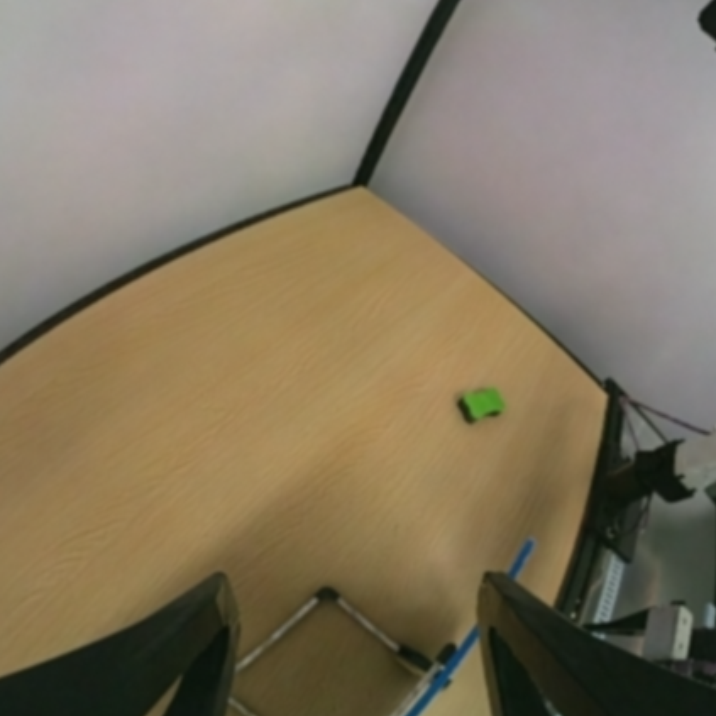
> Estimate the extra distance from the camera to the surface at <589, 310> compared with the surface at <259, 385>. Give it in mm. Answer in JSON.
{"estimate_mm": 260}
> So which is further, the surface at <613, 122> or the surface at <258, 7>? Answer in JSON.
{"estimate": "surface at <613, 122>"}
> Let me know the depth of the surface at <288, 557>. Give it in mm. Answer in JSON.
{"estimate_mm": 327}
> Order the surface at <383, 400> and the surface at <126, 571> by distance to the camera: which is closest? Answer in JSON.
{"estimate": "surface at <126, 571>"}
